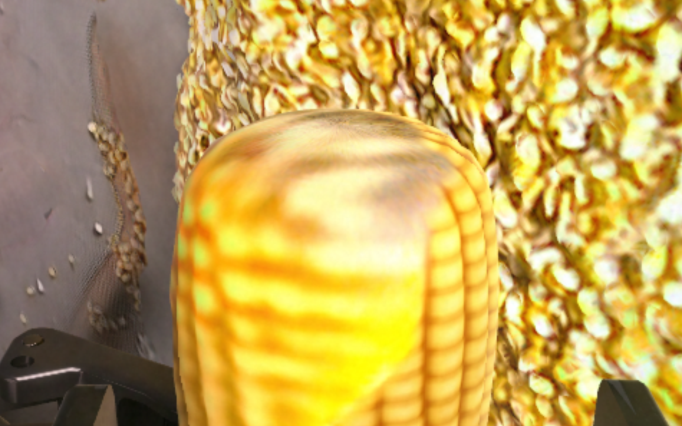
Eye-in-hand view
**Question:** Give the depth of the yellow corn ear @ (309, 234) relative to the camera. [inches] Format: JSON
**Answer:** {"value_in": 5.5}

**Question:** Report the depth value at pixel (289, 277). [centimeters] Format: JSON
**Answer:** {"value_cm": 14.0}

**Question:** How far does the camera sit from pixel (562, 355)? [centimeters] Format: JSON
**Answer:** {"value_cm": 32.7}

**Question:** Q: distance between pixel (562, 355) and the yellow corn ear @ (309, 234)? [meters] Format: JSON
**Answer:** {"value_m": 0.210}

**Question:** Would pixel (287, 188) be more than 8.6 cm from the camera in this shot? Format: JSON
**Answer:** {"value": true}

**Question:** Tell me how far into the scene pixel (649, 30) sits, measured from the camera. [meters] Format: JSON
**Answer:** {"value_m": 0.281}

